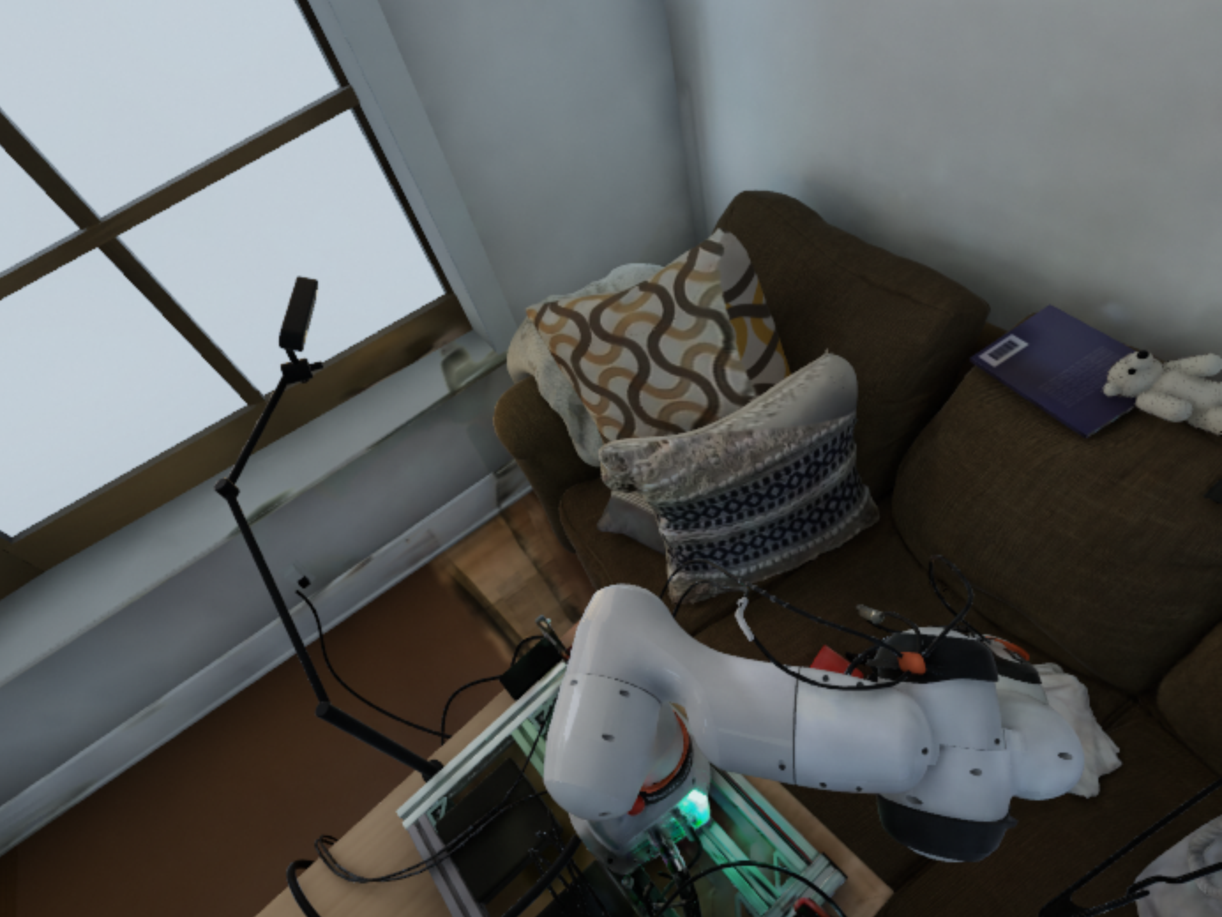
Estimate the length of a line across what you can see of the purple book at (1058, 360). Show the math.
True size: about 23.0 cm
Edge pixels: (1012, 329), (1132, 409)
Size in pixels = sqrt((1132 - 1012)^2 + (409 - 329)^2) = 144 px
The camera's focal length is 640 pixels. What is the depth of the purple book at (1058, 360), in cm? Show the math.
Depth = focal length * true size / size in pixels = 640 * 23.0 / 144 = 102.2 cm
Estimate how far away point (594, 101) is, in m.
1.647
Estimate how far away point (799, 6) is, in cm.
128.9
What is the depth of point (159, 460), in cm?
194.4
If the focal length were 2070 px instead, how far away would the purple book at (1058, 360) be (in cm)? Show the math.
Depth = focal length * true size / size in pixels = 2070 * 23.0 / 144 = 330.6 cm
